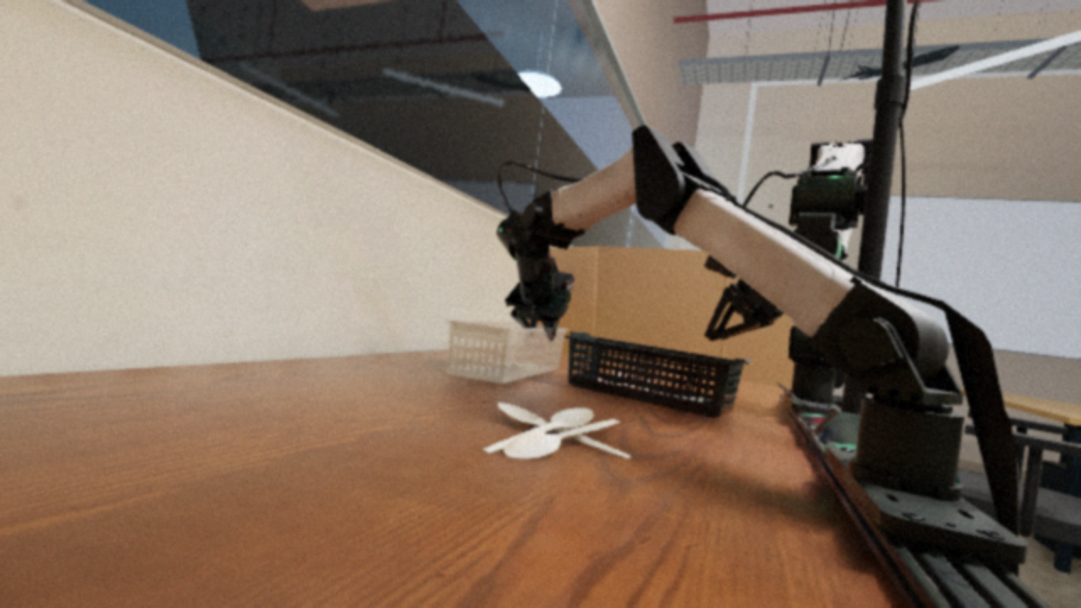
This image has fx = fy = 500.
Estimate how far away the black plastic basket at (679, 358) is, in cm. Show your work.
Actual size ≈ 9.2 cm
Edges: (649, 403), (657, 348)
Apparent size = √((657 - 649)² + (403 - 348)²) = 56 px
Distance from the camera = focal length · actual size / apparent size = 500 · 9.2 / 56 = 82.1 cm
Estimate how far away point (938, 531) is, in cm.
28.9
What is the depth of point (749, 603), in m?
0.248
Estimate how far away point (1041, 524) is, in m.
1.381
